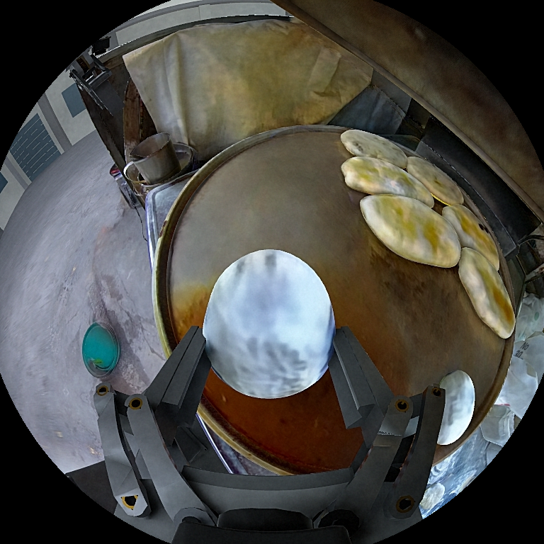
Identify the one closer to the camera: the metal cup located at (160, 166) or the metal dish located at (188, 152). the metal cup
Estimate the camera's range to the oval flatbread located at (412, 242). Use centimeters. roughly 19.5 centimeters
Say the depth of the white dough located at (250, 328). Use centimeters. roughly 9.3 centimeters
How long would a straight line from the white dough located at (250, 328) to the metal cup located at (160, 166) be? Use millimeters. roughly 387 millimeters
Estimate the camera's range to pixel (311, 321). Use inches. roughly 3.7 inches
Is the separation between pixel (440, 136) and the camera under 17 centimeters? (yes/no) no
